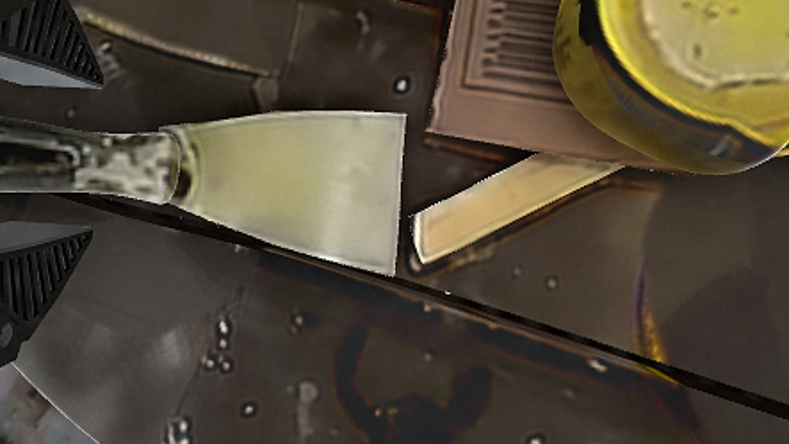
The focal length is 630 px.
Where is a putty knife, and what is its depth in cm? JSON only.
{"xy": [280, 189], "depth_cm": 21.7}
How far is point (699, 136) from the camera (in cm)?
17.3
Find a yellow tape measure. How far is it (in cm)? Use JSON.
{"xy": [754, 45], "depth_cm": 17.1}
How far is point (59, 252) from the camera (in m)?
0.18
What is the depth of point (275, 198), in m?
0.22
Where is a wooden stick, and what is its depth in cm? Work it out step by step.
Pixel: (524, 186)
Endpoints: (415, 242), (583, 158)
Apparent size = sqrt((583 - 415)^2 + (242 - 158)^2) = 188 px
Actual size: about 6.3 cm
Distance = focal length * actual size / apparent size = 630 * 6.3 / 188 = 21.1 cm
